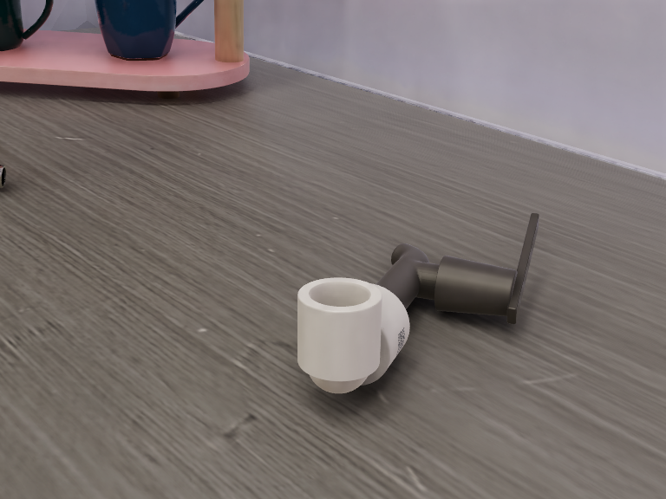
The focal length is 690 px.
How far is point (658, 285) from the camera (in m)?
0.41
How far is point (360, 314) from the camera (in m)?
0.26
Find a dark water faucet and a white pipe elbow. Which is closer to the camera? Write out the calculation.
Dark water faucet: pixel (444, 281), depth ≈ 34.8 cm
White pipe elbow: pixel (349, 313), depth ≈ 25.9 cm
Compare the depths: 25.9 < 34.8
Closer: white pipe elbow
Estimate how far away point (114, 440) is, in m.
0.27
